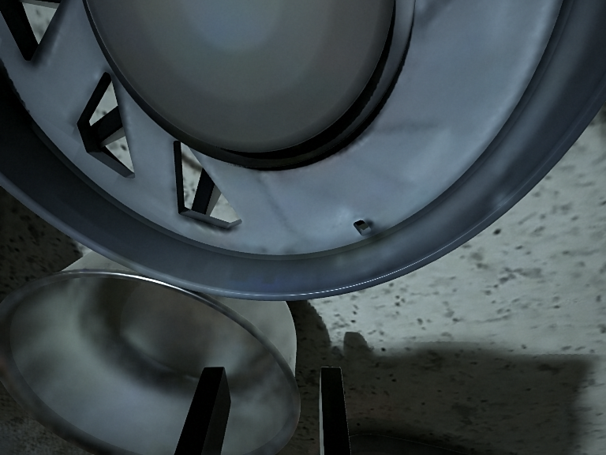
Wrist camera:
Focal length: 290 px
Give me the depth of the point at (462, 332).
A: 11 inches B: 5 inches
B
From where this photo was taken, how far away is the point at (410, 404)?
A: 10 inches B: 6 inches C: 4 inches D: 17 inches
B
What depth does the camera see the point at (555, 289) at?
A: 5 inches B: 18 inches C: 9 inches
A
distance camera the point at (574, 350)
A: 29 inches B: 5 inches C: 9 inches D: 17 inches
B
Which would the camera see as farther away: the point at (360, 227) or the point at (450, 342)?
A: the point at (450, 342) B: the point at (360, 227)
A
Please compute the straight-line distance between the point at (574, 350) and the point at (360, 227).
A: 6 inches B: 10 inches
A
what is distance between the point at (462, 332) and the point at (196, 253)
A: 3 inches B: 2 inches C: 5 inches D: 1 inch
C
